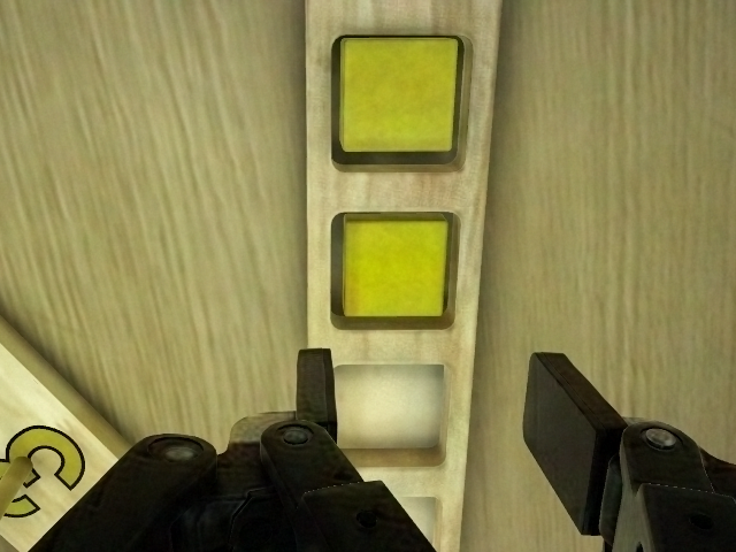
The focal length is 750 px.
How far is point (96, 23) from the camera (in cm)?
21.9
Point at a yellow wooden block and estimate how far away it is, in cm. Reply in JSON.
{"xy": [403, 94], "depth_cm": 20.8}
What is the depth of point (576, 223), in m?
0.241
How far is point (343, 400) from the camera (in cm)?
25.8
